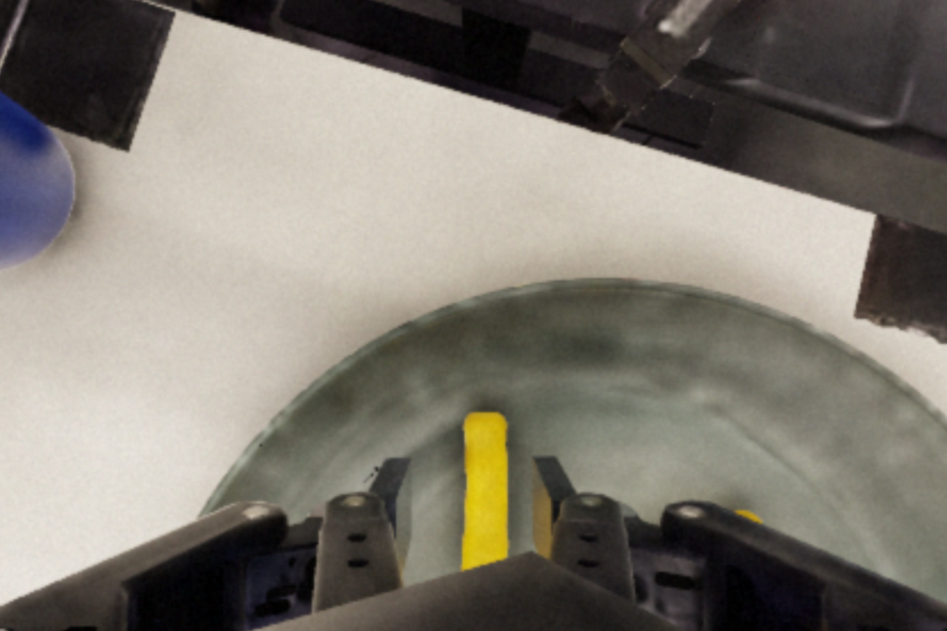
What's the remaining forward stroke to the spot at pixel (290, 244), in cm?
3 cm.
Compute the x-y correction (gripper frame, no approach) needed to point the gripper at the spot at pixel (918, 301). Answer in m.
Right: 0.14 m, up: 0.05 m.
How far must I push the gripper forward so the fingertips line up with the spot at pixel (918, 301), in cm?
3 cm.
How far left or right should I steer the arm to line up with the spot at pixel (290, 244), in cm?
Left: 6 cm.
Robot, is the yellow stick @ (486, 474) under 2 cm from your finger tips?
Yes.
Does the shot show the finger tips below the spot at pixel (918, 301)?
Yes.
